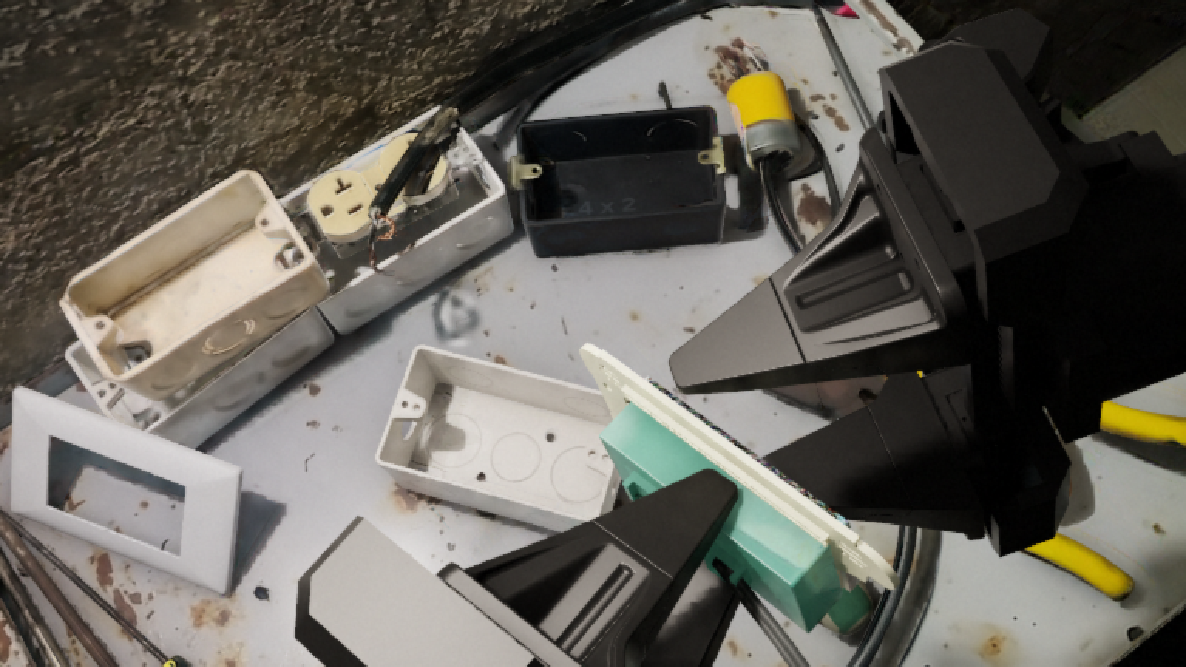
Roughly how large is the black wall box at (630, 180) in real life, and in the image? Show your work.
True size ≈ 10.6 cm
Edge pixels: (508, 191), (725, 173)
Apparent size = √((725 − 508)² + (191 − 173)²) = 218 px
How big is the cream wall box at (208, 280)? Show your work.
True size ≈ 10.4 cm
Edge pixels: (89, 356), (294, 227)
Apparent size = √((294 − 89)² + (356 − 227)²) = 242 px
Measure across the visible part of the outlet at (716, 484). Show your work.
True size ≈ 9.8 cm
Edge pixels: (583, 344), (832, 607)
Apparent size = √((832 − 583)² + (607 − 344)²) = 362 px
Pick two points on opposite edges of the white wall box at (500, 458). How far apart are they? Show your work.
True size ≈ 7.0 cm
Edge pixels: (486, 510), (525, 370)
Apparent size = √((525 − 486)² + (510 − 370)²) = 145 px
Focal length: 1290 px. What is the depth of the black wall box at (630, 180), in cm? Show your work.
Depth = focal length × true size / apparent size = 1290 × 10.6 / 218 = 62.7 cm
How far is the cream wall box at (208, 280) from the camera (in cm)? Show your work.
Depth = focal length × true size / apparent size = 1290 × 10.4 / 242 = 55.4 cm
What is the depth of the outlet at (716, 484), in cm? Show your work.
Depth = focal length × true size / apparent size = 1290 × 9.8 / 362 = 34.9 cm
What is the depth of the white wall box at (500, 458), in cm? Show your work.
Depth = focal length × true size / apparent size = 1290 × 7.0 / 145 = 62.3 cm
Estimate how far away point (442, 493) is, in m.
0.603
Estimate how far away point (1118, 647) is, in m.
0.573
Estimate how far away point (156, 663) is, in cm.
60.1
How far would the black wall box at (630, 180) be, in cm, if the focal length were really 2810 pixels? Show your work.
Depth = focal length × true size / apparent size = 2810 × 10.6 / 218 = 136.6 cm
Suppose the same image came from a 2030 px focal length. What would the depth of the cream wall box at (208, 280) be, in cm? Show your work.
Depth = focal length × true size / apparent size = 2030 × 10.4 / 242 = 87.2 cm
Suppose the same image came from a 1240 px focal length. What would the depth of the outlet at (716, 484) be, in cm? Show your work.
Depth = focal length × true size / apparent size = 1240 × 9.8 / 362 = 33.6 cm
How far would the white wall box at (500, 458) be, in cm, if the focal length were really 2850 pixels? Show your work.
Depth = focal length × true size / apparent size = 2850 × 7.0 / 145 = 137.6 cm
